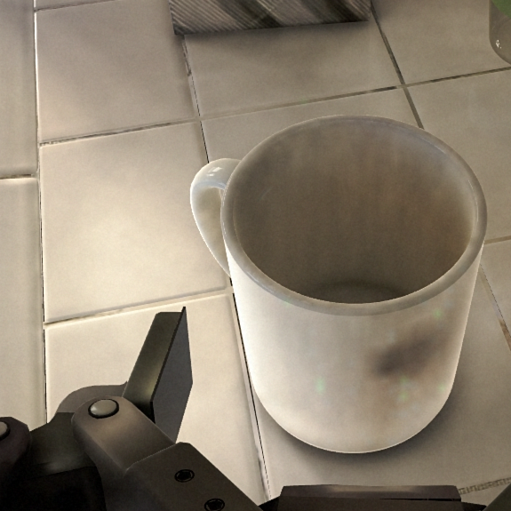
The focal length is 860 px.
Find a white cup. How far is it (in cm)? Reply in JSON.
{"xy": [375, 357], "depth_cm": 26.7}
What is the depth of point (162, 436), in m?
0.15
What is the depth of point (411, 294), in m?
0.25
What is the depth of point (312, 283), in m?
0.36
